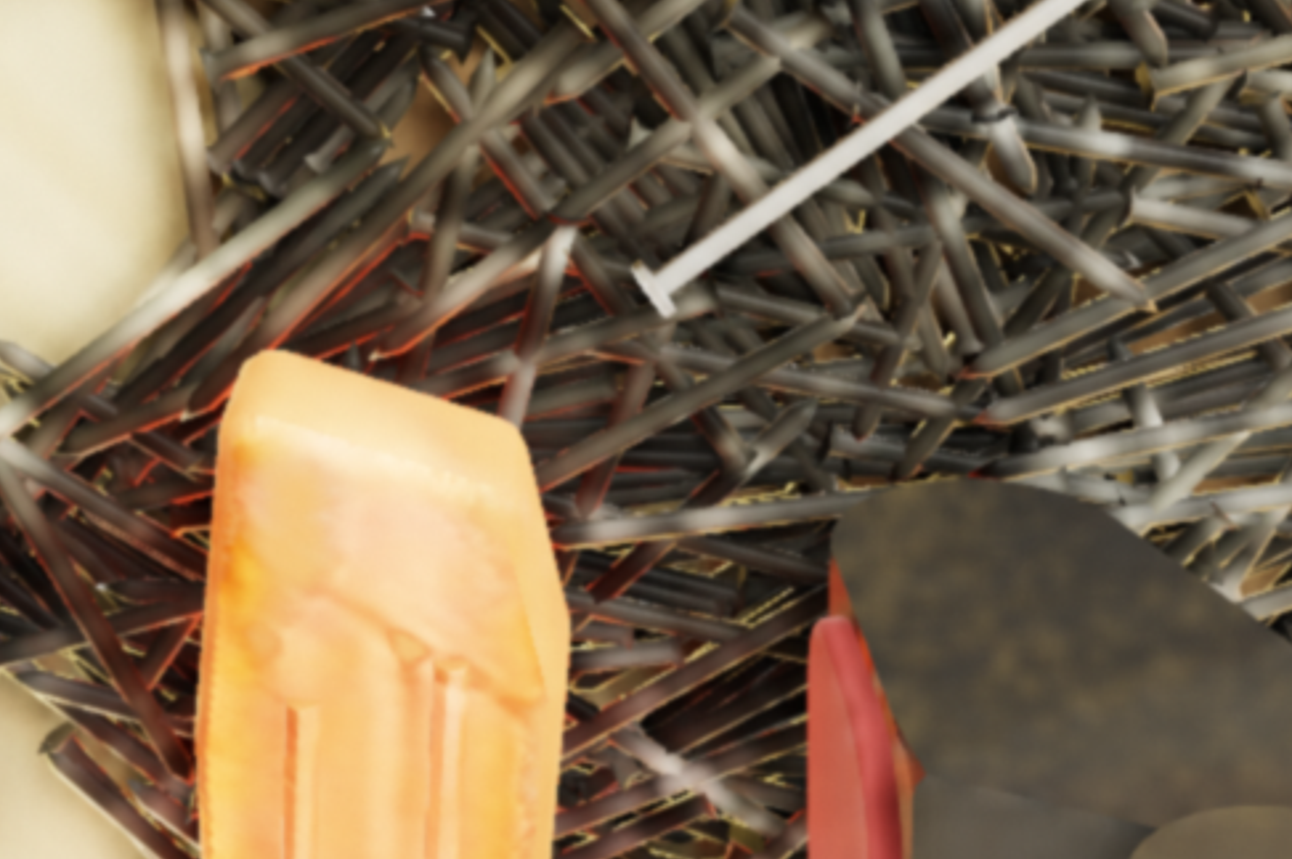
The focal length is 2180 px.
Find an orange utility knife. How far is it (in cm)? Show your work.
Location: (340, 783)
Edges: (199, 798), (554, 827)
Span in the image = √((554 − 199)² + (827 − 798)²) = 356 px
Actual span ≈ 3.1 cm
Distance = focal length × actual span / span in the image = 2180 × 3.1 / 356 = 19.0 cm
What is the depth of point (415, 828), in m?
0.186
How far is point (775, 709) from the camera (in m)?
0.210
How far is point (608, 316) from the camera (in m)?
0.195
